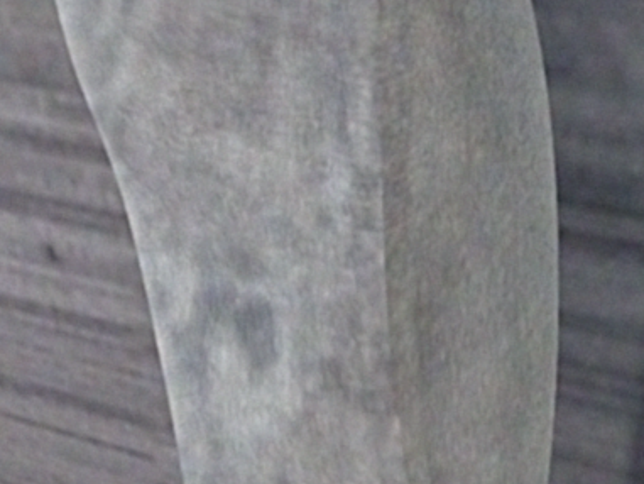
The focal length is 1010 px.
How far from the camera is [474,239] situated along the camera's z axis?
22.2 cm

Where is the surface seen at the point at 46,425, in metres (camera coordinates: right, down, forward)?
(-0.226, 0.152, 0.851)

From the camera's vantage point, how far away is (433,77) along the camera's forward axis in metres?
0.182

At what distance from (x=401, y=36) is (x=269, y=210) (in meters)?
0.052

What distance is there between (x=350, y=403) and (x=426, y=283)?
0.103 ft

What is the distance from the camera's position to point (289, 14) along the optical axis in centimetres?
17.7

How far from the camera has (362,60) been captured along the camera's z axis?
0.558 feet

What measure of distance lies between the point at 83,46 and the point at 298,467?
0.355ft

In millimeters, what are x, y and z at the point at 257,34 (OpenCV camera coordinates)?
(-11, -37, 184)

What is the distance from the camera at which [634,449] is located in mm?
619

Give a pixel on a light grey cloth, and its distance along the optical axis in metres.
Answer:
[300, 327], 0.215 metres

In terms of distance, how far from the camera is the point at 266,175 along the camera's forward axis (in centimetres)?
20.1

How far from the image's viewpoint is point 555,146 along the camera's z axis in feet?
1.816

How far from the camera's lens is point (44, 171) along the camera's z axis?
723mm
